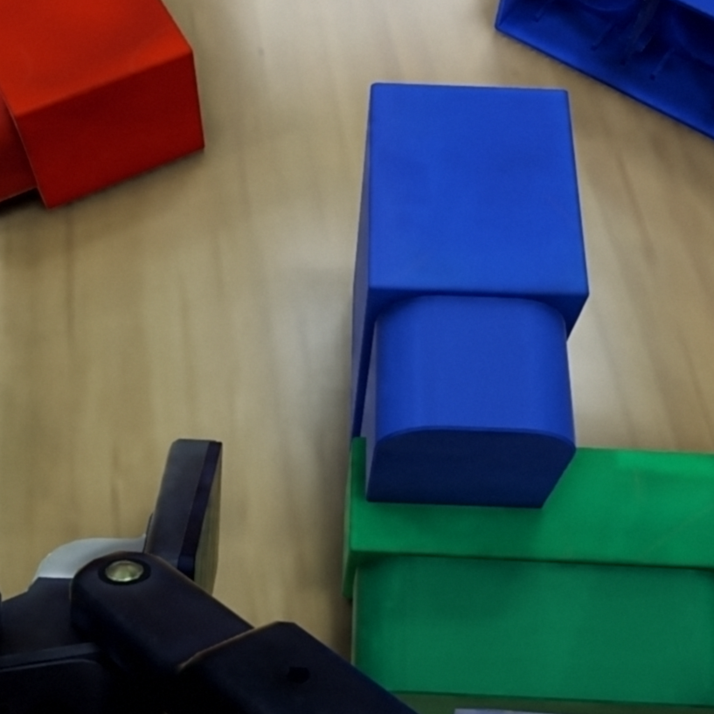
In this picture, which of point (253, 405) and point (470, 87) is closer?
point (470, 87)

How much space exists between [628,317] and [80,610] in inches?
5.62

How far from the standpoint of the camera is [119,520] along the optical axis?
7.53 inches

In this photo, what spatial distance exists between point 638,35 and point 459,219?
0.390 feet

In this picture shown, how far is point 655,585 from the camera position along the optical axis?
0.160 meters

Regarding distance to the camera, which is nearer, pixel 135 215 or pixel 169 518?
pixel 169 518

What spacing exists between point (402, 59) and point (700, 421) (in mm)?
110

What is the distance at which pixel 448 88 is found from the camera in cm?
16.1

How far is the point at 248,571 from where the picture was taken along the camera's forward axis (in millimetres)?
188

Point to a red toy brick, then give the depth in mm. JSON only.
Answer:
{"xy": [2, 51], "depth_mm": 202}

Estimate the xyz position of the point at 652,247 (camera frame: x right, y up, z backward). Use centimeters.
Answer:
(6.4, 2.4, -22.6)

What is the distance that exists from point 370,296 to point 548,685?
2.47 inches

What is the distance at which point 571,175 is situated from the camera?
15.4cm

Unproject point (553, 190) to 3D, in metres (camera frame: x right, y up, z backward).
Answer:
(0.029, 0.025, -0.153)

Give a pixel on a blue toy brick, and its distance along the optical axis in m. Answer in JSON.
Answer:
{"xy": [481, 172], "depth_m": 0.153}

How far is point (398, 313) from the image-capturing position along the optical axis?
5.75 inches

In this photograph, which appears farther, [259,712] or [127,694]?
[127,694]

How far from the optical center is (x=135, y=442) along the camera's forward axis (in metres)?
0.199

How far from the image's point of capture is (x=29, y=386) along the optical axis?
203mm
